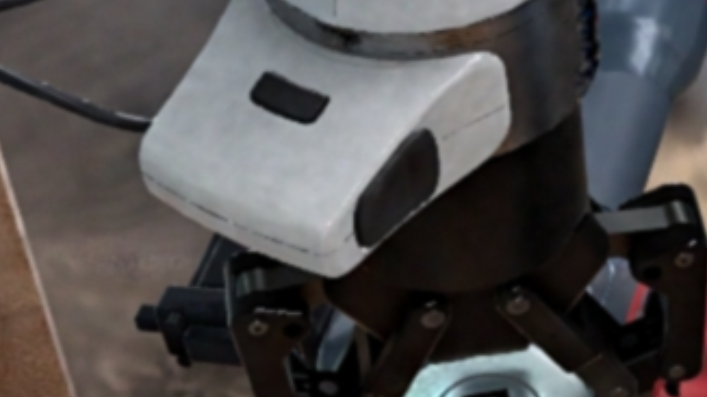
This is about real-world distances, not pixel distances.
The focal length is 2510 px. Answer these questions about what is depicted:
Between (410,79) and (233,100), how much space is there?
4.7 cm

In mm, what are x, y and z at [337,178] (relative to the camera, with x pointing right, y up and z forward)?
(-4, 5, 614)

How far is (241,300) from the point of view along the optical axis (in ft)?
2.381

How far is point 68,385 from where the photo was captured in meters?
0.665

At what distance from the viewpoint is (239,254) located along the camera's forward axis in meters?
0.739

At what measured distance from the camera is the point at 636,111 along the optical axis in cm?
102.9

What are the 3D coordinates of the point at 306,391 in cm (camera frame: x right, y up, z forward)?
(-1.4, -5.9, 76.2)

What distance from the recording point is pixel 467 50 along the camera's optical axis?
62.3 centimetres

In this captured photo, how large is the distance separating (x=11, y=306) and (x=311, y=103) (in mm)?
92

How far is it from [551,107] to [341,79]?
0.191 feet

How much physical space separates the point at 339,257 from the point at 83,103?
0.118 meters

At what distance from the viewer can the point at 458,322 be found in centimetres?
73.5

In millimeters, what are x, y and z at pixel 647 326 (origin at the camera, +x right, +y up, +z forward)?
(89, -39, 764)

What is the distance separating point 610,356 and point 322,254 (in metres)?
0.166

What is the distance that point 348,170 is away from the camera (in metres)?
0.615

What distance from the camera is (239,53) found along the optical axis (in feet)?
2.111

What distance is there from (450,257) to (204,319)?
0.321 m

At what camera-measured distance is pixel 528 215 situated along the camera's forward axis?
2.227 feet
